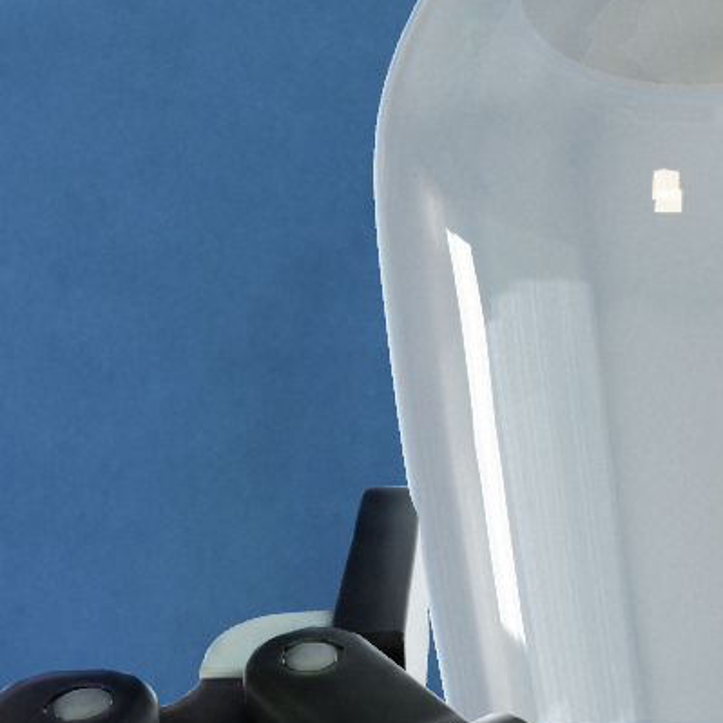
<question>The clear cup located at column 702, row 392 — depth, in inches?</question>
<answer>5</answer>
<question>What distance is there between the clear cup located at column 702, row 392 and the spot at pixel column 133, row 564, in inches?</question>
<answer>5</answer>
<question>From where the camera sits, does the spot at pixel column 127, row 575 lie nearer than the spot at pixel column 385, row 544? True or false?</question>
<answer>false</answer>
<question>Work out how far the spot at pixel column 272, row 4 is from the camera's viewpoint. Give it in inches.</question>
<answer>10</answer>
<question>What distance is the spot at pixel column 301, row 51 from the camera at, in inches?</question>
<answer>10</answer>
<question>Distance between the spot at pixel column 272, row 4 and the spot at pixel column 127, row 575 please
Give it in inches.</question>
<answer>4</answer>
